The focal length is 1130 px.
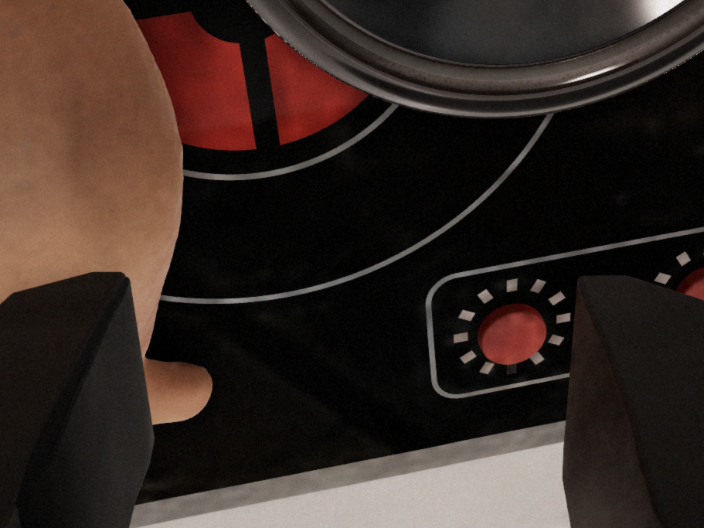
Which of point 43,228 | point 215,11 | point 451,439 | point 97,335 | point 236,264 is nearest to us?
point 97,335

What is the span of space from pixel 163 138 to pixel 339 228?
53 mm

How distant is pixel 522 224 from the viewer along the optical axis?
0.627 ft

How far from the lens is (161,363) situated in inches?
7.23

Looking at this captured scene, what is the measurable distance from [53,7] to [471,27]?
0.213ft

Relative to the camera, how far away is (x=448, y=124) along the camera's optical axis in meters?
0.177

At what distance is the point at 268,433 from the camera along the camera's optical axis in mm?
207

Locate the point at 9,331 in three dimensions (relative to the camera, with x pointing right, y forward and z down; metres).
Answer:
(-0.030, 0.099, 0.006)

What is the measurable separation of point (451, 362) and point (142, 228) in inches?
3.36

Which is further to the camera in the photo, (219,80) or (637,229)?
(637,229)

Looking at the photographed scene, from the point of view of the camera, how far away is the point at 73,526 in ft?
0.286

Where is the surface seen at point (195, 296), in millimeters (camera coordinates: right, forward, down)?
(-26, 187, 5)

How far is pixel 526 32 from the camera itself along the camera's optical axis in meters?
0.168

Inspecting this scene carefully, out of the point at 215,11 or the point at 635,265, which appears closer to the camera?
the point at 215,11

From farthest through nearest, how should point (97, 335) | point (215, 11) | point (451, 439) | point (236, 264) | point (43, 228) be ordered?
point (451, 439)
point (236, 264)
point (215, 11)
point (43, 228)
point (97, 335)

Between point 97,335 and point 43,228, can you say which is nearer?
point 97,335

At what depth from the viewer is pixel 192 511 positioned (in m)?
0.215

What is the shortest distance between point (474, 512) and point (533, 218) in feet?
0.250

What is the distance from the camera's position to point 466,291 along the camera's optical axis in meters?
0.197

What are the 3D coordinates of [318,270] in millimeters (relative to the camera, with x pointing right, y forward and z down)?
(-6, 188, 1)

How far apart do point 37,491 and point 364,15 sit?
0.328ft

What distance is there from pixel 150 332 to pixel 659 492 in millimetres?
104

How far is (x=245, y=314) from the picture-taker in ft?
0.626
